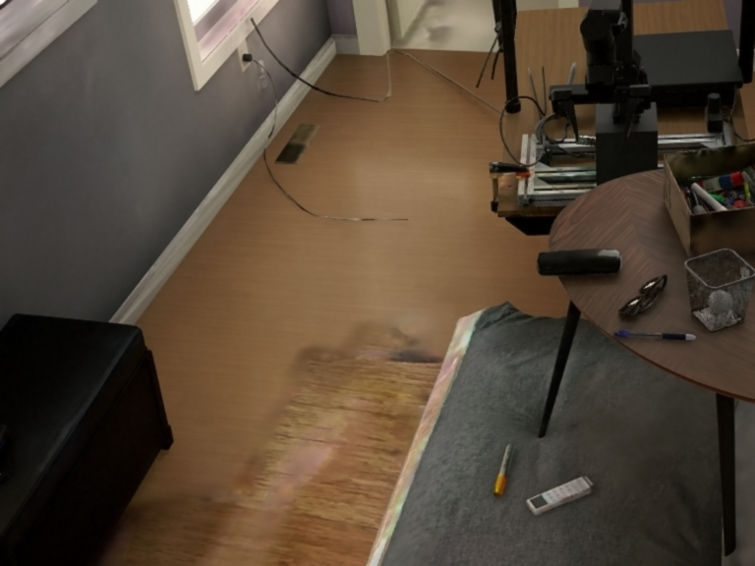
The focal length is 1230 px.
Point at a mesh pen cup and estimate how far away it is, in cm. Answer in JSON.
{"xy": [725, 320], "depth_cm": 215.9}
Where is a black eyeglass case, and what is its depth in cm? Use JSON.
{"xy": [606, 259], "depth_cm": 234.3}
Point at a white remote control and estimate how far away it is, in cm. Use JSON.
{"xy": [580, 486], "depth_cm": 254.8}
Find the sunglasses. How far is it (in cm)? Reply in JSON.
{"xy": [624, 310], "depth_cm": 222.6}
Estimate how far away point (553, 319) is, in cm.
306.5
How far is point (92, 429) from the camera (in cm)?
306.5
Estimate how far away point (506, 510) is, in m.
2.556
